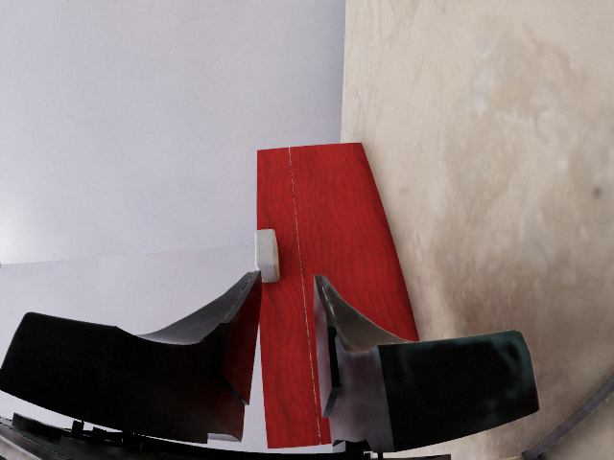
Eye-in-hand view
- the spot at (106, 141) range from camera (centimetres): 37
- true distance the spot at (58, 226) to the spot at (212, 107) (centimetres): 43
- the spot at (272, 172) distance from lens (centimetres): 24
- true distance the spot at (272, 172) to the spot at (439, 103) (centimetres): 15
- viewer distance to the spot at (212, 107) (centimetres): 36
- farther one between the spot at (383, 43) and the spot at (58, 226): spot at (58, 226)
- the spot at (439, 103) camera range (centimetres): 12
